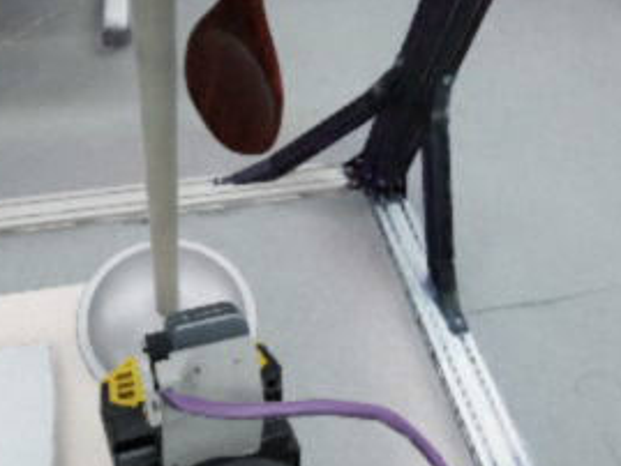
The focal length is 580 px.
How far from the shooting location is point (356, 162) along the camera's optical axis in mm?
1361

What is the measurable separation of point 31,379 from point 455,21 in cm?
87.5

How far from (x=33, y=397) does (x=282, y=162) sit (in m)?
0.91

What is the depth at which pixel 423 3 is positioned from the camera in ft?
3.40

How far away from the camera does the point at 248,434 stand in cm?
31.7

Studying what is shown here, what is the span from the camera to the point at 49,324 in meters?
0.46

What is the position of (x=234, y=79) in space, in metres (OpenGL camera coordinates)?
(-0.044, 0.087, -0.318)

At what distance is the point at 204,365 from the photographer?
294 millimetres

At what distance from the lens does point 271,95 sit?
11.62 inches

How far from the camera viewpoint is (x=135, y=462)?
1.011 feet

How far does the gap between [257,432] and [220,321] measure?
6.3cm

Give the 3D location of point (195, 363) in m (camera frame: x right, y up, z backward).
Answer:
(-0.059, -0.063, -0.292)

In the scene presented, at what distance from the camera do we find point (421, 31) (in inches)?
41.51
